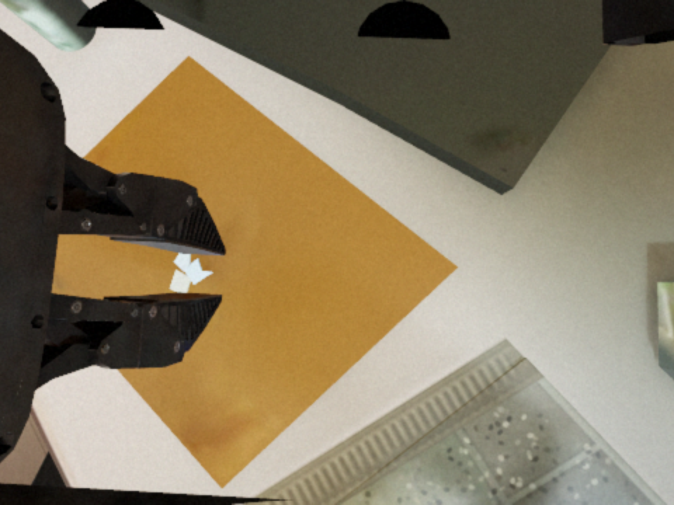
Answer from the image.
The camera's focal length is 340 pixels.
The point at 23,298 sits 6.4 centimeters from the camera.
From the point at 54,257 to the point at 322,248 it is 16.1 centimeters.
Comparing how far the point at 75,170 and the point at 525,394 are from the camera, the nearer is the point at 75,170.
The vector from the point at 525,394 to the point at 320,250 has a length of 15.3 centimeters.
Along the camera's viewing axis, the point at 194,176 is 23.1 centimeters out.
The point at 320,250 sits 22.3 centimeters from the camera.
